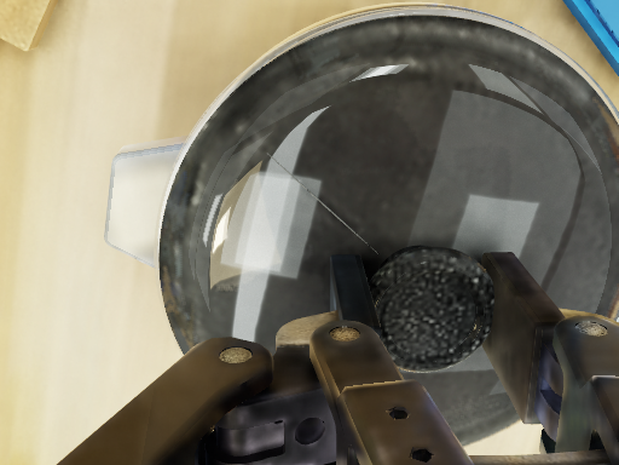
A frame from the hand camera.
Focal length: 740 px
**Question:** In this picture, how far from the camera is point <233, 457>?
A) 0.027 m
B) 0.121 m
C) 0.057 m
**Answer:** B

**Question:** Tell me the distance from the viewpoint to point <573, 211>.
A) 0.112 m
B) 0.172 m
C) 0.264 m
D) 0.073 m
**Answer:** B

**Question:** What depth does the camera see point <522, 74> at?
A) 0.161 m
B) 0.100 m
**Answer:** A

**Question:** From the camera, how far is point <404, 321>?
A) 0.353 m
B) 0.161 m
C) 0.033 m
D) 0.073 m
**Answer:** B

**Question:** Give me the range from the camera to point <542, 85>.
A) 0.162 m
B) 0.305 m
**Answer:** A

